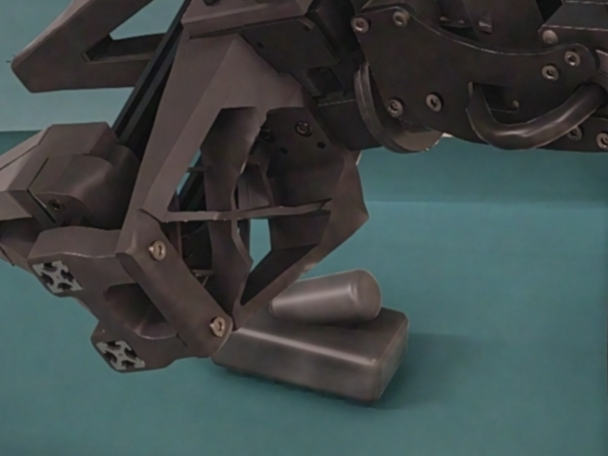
How far away does the spot at x=534, y=345 sit from the point where this was shot?
(A) 4 feet
(B) 2 feet
-> (A)
Find the distance between the spot at x=101, y=16 and the camera.
(A) 6 feet
(B) 3 feet
-> (B)
the depth at the spot at x=273, y=119?
(A) 5 feet
(B) 3 feet
-> (B)
Would the spot at x=172, y=183 be more than 2 feet from the camera in this shot?
(A) Yes
(B) No
-> (A)
Can you tell if the spot at x=554, y=252 is more than 2.9 feet away from the camera?
(A) Yes
(B) No
-> (A)
Depth of the spot at x=323, y=430 from the viewer?
(A) 2 feet
(B) 4 feet
-> (B)
Estimate how far the spot at x=273, y=119 lies from the spot at x=323, y=430 in the physical scene. Roughly is fine.
-> 1 foot
